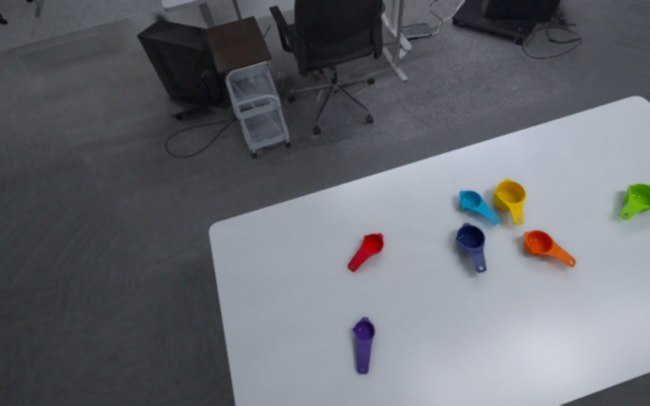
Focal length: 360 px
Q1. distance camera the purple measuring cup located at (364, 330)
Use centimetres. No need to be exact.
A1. ~94 centimeters

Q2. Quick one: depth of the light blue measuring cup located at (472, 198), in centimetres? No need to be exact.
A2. ~111 centimeters

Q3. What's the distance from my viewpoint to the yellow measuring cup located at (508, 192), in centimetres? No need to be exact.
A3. ~111 centimeters

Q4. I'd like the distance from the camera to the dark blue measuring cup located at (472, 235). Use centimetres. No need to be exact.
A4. ~105 centimeters

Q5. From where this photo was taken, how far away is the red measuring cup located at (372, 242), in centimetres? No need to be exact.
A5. ~107 centimeters

